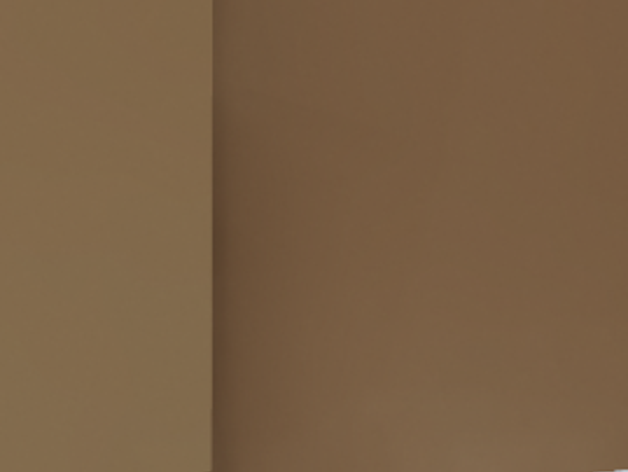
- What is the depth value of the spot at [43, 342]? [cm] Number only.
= 52.2
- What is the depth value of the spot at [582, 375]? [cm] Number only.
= 58.0
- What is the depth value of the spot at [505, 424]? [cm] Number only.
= 57.6
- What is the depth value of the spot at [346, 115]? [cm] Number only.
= 53.5
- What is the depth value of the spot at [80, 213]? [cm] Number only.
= 51.7
